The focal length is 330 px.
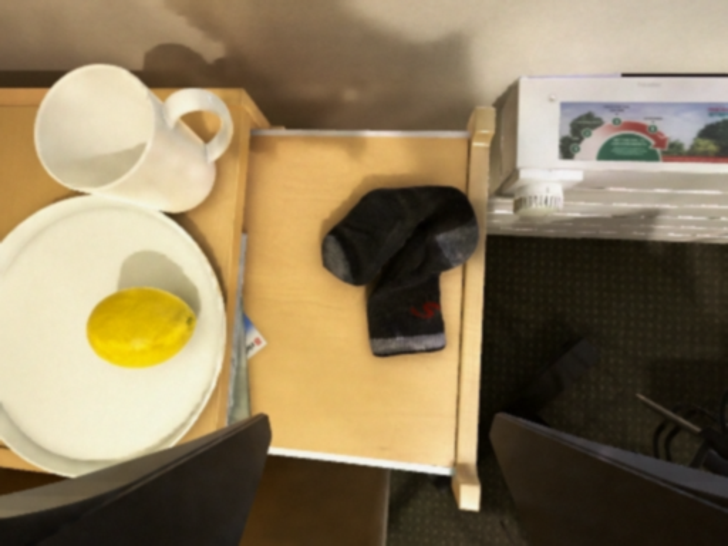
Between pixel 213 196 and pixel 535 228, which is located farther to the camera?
pixel 535 228

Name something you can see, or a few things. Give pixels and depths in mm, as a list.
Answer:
- small card [253, 341]: 347 mm
- black socks [414, 277]: 300 mm
- white mug [145, 161]: 228 mm
- white ridged knob [546, 201]: 425 mm
- yellow lemon [164, 322]: 265 mm

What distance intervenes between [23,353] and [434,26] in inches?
21.48

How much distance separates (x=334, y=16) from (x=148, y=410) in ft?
1.459

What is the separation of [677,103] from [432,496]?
105.7cm

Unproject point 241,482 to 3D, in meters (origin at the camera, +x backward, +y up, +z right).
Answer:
(-0.085, -0.055, -0.032)

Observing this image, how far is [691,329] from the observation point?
0.925 metres

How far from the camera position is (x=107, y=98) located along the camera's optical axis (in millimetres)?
261

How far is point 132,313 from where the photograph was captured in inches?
10.02

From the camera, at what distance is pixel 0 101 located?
0.353 meters

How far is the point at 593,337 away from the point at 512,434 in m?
1.068

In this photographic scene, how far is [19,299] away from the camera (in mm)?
332

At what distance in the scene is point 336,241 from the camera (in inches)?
12.29

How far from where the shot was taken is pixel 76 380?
0.321m

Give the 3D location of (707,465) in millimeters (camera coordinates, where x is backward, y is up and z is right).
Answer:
(-401, -236, 420)

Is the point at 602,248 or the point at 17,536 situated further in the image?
the point at 602,248

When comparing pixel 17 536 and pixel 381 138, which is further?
pixel 381 138

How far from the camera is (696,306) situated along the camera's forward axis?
0.927 metres
